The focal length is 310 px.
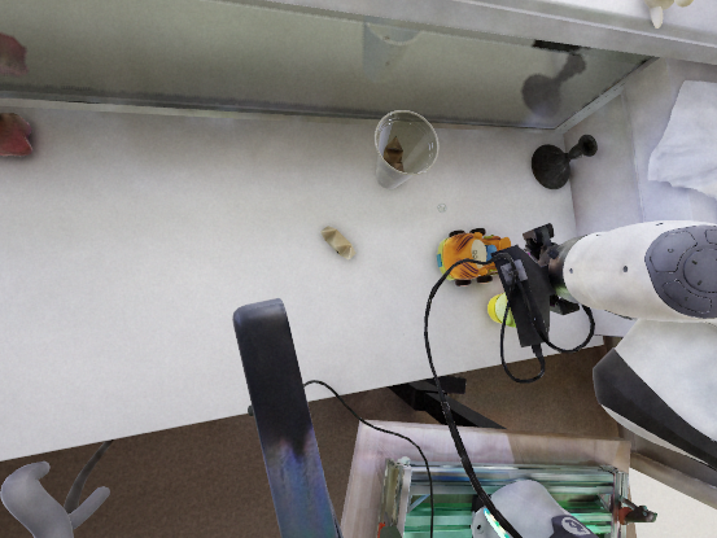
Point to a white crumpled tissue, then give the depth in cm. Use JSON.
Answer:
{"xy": [698, 158], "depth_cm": 37.2}

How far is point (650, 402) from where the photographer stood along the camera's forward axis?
229 millimetres

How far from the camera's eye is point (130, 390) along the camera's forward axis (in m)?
0.457

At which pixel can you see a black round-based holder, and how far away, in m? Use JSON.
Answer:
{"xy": [556, 173], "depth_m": 0.587}

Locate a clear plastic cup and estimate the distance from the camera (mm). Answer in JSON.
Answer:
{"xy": [422, 139], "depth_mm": 475}

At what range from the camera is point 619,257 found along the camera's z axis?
23.5 centimetres

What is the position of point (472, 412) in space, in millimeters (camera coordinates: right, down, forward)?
(293, 358, 715)

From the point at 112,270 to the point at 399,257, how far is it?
1.365 ft

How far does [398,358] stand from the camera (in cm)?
51.3

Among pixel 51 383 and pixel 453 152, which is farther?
pixel 453 152

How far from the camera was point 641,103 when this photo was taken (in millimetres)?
447

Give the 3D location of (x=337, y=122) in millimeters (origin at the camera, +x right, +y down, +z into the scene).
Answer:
(-25, -246, 548)

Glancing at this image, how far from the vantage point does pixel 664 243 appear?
20.6 centimetres

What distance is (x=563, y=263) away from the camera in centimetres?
33.1

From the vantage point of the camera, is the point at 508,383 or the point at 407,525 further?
the point at 508,383

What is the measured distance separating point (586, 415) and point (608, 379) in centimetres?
172.4

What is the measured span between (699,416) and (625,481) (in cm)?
52.8

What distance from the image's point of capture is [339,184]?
53.7cm

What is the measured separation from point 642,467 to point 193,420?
6.924 feet

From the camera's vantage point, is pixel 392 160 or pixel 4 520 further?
pixel 4 520
